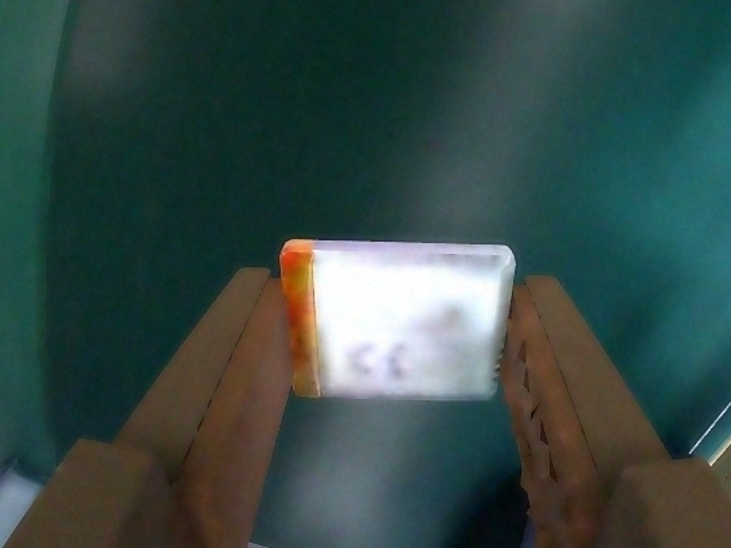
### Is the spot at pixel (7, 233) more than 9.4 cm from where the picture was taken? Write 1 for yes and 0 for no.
1

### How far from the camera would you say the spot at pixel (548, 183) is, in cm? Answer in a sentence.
The range from the camera to the spot at pixel (548, 183) is 15.7 cm.

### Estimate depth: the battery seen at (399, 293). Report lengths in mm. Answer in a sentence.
The battery seen at (399, 293) appears at a camera distance of 60 mm.

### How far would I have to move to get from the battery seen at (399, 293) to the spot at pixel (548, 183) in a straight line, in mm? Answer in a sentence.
Taking depth into account, the battery seen at (399, 293) and the spot at pixel (548, 183) are 115 mm apart.

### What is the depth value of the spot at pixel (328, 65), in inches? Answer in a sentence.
Measured from the camera, the spot at pixel (328, 65) is 5.7 in away.

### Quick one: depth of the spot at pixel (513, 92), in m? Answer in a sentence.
In camera coordinates, the spot at pixel (513, 92) has a depth of 0.144 m.

